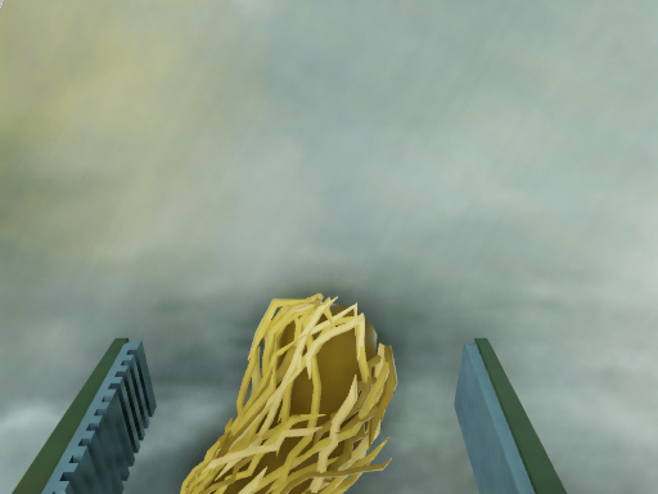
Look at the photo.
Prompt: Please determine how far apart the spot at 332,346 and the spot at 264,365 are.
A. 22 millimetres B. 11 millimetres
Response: A.

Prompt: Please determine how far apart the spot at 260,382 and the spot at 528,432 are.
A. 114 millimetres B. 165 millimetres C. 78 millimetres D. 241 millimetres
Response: C.

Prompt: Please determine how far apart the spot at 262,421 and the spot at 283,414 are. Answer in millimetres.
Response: 8 millimetres

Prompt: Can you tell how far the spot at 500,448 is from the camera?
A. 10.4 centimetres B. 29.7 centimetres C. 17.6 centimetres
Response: A.

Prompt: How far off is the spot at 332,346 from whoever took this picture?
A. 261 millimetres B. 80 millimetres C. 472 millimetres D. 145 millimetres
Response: D.

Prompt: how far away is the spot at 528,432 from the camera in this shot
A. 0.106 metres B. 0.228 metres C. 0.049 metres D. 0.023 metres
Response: A.

